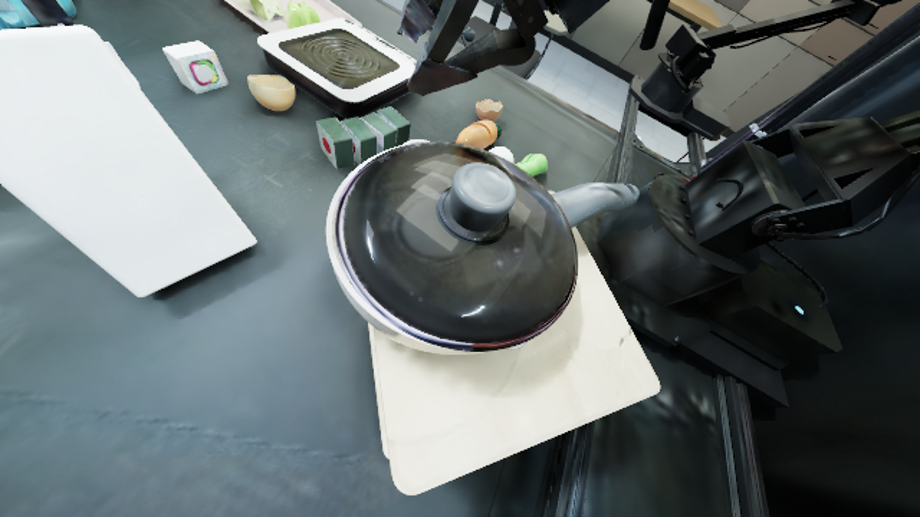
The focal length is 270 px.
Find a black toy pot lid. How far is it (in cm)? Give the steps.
Pixel: (406, 219)
Edge pixels: (343, 190), (569, 302)
Size in the image = sqrt((569 - 343)^2 + (302 - 190)^2) = 252 px
Actual size ≈ 10.9 cm
Depth = focal length * actual size / size in the image = 270 * 10.9 / 252 = 11.7 cm
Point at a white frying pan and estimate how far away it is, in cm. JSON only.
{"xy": [396, 335], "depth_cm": 9.8}
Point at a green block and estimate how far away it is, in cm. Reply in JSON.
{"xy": [374, 119], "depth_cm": 30.5}
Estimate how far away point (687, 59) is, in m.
0.52
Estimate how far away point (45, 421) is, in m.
0.15
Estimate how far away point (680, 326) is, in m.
0.29
